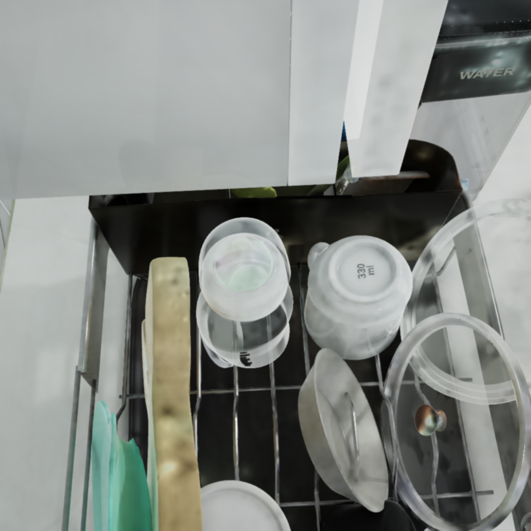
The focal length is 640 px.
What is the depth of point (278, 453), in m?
0.478
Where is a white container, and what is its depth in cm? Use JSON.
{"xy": [360, 285], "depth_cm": 47.8}
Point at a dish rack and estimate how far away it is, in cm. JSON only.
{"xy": [96, 240], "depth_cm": 52.2}
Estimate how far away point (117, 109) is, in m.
0.212
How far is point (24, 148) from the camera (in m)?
0.227
